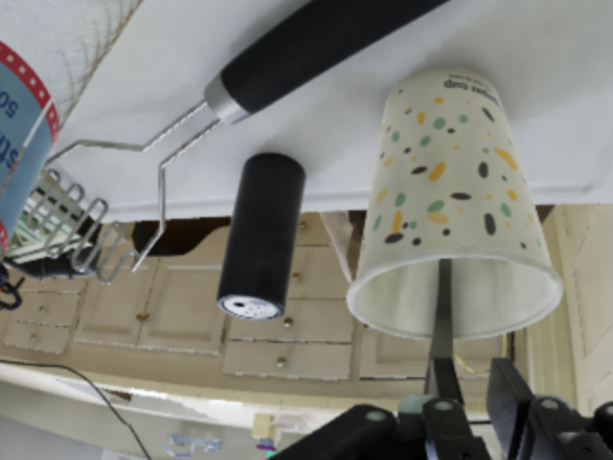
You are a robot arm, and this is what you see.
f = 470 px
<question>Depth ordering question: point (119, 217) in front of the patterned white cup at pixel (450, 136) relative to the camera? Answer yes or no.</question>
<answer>No</answer>
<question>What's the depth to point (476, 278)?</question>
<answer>Roughly 21.6 centimeters</answer>
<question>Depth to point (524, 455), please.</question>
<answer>Roughly 10.9 centimeters</answer>
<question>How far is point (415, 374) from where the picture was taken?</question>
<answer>Roughly 134.6 centimeters</answer>
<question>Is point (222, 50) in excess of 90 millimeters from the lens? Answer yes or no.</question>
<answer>Yes</answer>
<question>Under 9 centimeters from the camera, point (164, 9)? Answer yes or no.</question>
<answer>No</answer>
